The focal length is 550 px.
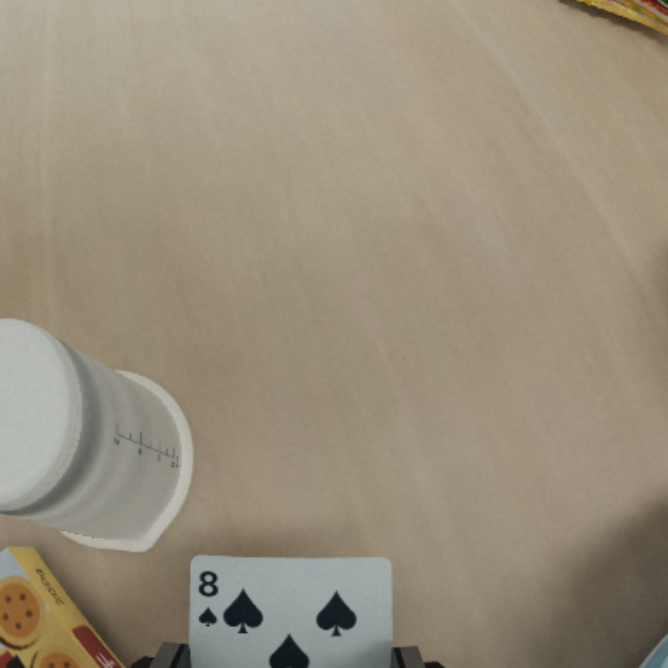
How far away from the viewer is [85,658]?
158mm

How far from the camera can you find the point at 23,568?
17.0 cm

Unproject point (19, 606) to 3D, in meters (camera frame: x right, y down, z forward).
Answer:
(-0.115, 0.104, 0.163)

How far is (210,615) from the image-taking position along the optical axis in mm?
139

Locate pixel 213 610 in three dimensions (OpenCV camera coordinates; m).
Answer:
(-0.033, 0.079, 0.140)

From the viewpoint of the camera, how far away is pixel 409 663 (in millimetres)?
122

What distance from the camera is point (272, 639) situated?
0.450 feet

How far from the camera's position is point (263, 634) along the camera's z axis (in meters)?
0.138

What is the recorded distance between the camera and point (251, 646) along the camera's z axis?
13.6 centimetres

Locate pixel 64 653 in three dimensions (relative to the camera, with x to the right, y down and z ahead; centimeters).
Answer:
(-9.5, 11.8, 15.8)

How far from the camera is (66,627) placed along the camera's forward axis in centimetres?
16.4

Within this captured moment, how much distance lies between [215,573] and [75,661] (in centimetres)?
7.9

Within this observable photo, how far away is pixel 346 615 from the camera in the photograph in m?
0.141
